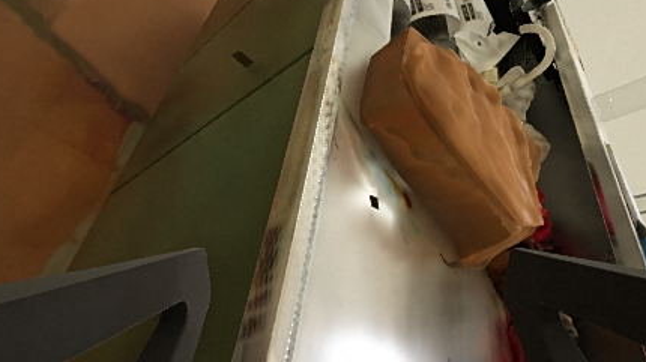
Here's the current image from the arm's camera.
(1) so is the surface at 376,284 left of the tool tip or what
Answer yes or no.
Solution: No.
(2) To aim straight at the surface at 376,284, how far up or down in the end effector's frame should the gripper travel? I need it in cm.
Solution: Down 19.5 centimeters.
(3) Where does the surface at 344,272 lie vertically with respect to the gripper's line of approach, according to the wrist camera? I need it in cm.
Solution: Down 16.3 centimeters.
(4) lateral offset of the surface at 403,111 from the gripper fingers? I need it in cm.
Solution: Right 7.8 centimeters.
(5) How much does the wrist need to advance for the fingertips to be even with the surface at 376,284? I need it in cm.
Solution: 29.8 centimeters.
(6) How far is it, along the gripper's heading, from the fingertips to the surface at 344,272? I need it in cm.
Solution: 27.1 centimeters.
